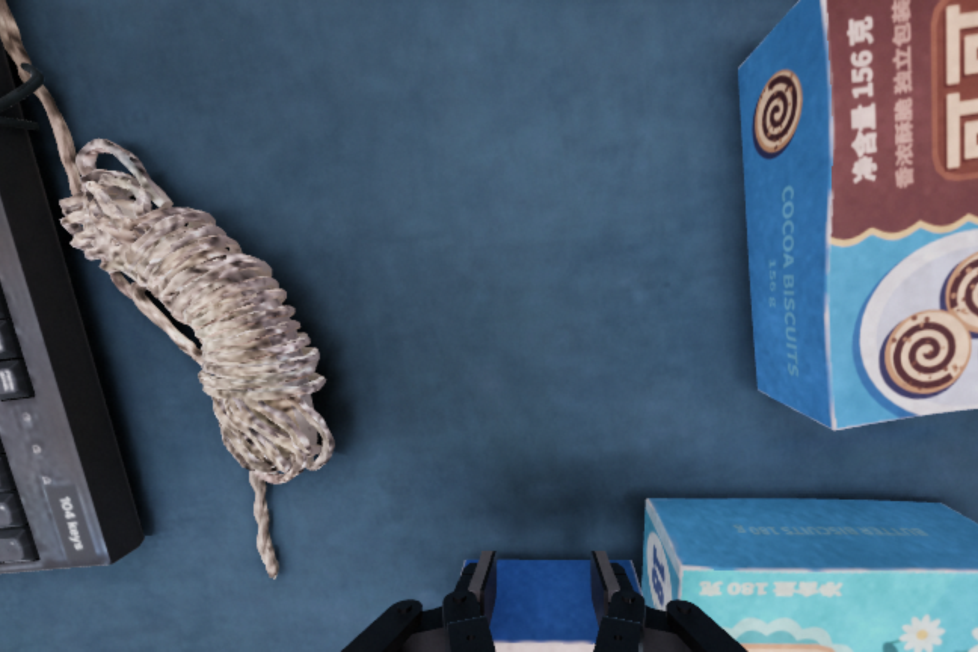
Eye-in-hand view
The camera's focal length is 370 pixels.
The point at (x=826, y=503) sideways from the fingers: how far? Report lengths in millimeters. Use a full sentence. Laterally, the point at (x=826, y=503) lies away from the gripper tips by 152mm right.
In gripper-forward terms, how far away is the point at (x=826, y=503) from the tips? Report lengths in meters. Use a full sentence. The forward offset of the point at (x=826, y=503) from the gripper's fingertips along the gripper's axis is 0.022m.
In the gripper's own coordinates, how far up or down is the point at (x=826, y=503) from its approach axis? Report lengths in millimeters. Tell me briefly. You'd move 26mm up.
